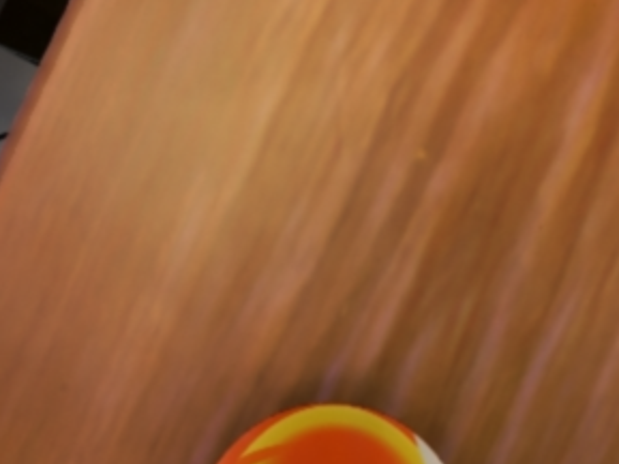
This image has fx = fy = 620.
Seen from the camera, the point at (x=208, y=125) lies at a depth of 16.9 cm.
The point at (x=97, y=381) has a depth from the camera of 17.4 cm.
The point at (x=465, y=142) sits 16.7 cm from the camera.
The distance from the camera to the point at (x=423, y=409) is 17.0 cm.
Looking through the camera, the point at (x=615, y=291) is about 16.7 cm away.
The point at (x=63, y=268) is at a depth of 17.3 cm.
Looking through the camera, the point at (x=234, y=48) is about 16.8 cm away.
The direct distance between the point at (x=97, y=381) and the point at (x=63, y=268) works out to 3.2 cm.
